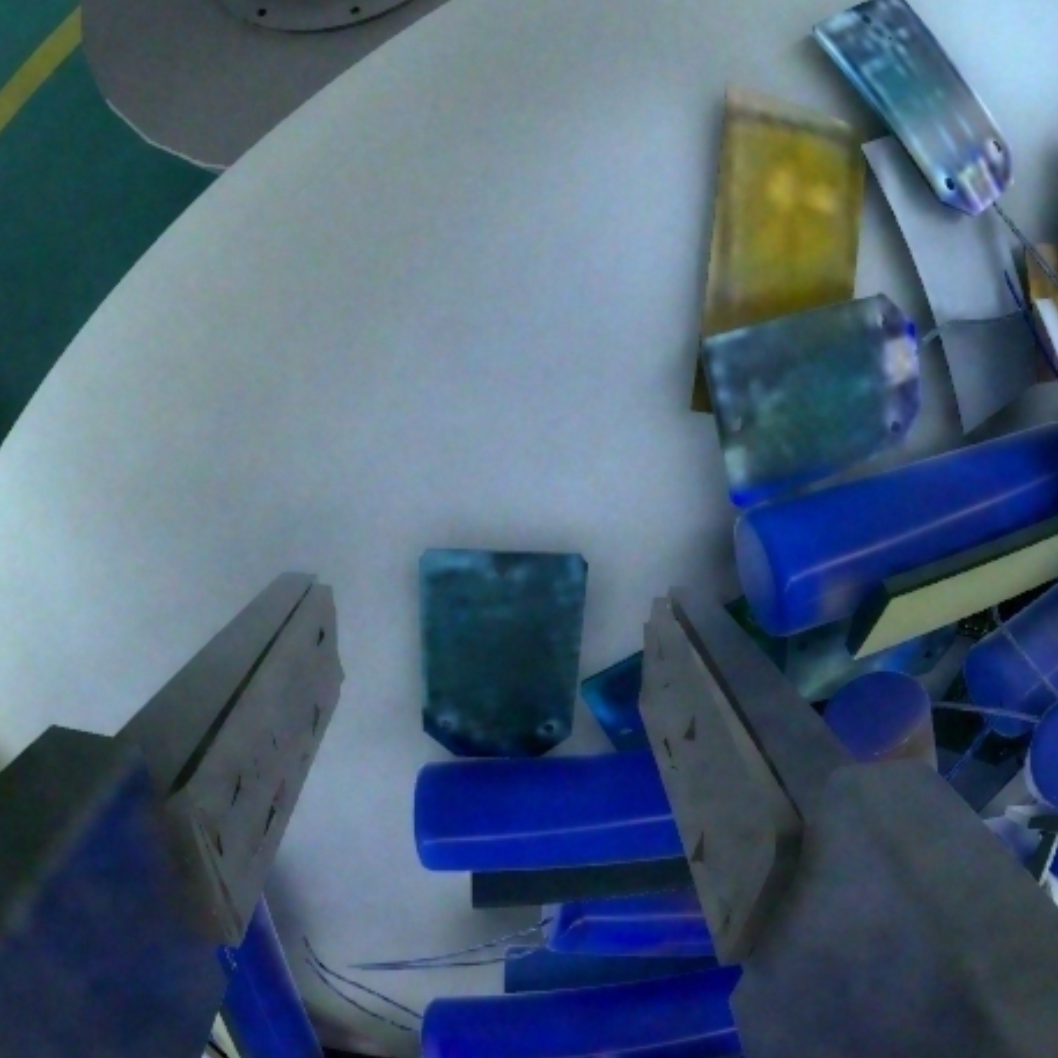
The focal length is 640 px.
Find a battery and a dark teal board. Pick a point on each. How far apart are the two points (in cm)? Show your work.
Battery: pixel (941, 538), depth ≈ 7.3 cm
Dark teal board: pixel (515, 635), depth ≈ 9.5 cm
Gap in the image plane ≈ 6.0 cm
Depth gap = 9.5 − 7.3 = 2.2 cm
Distance = √(gap in the image plane² + depth gap²) = √(6.0² + 2.2²) = 6.4 cm
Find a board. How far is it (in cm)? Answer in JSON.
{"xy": [839, 376], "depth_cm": 8.0}
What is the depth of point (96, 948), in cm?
2.4
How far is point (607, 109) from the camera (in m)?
0.074
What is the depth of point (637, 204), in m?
0.078
